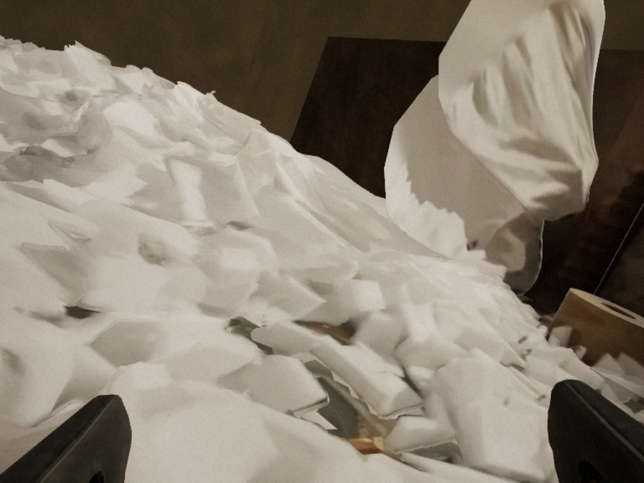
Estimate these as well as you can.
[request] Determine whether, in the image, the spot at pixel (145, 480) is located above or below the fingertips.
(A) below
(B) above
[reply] (A) below
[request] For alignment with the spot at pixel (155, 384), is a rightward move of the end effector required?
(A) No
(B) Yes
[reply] (A) No
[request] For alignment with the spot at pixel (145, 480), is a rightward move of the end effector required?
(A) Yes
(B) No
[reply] (B) No
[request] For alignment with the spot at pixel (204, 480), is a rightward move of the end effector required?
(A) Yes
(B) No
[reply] (B) No
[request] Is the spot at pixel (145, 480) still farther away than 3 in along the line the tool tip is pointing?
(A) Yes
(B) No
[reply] (A) Yes
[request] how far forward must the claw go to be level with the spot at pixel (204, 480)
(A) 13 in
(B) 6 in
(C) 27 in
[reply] (B) 6 in
